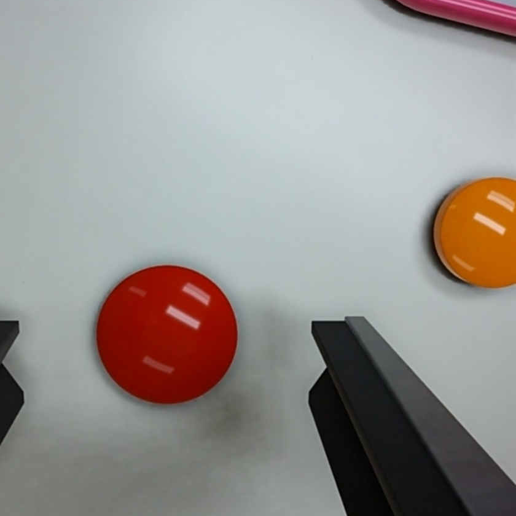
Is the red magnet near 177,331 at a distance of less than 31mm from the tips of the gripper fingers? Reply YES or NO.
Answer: YES
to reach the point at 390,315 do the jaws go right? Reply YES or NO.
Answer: YES
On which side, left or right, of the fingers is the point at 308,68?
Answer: right
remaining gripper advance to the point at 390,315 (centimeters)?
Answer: 2.7
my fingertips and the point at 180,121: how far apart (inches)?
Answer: 2.4
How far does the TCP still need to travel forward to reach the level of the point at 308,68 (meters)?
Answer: 0.036
